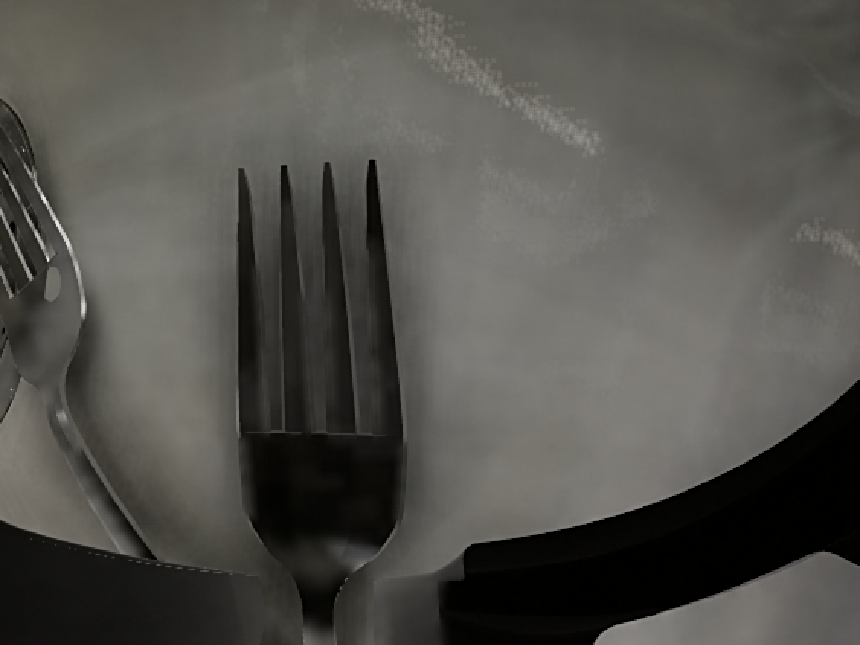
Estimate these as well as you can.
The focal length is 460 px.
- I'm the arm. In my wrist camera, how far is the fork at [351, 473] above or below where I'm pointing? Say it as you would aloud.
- twenty-three millimetres up
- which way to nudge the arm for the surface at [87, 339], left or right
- left
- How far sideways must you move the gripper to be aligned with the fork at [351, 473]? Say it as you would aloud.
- seven millimetres right
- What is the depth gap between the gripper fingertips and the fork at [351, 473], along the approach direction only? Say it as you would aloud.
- nine millimetres
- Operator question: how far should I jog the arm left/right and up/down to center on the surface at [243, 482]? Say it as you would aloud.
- fourteen millimetres left / twenty millimetres up
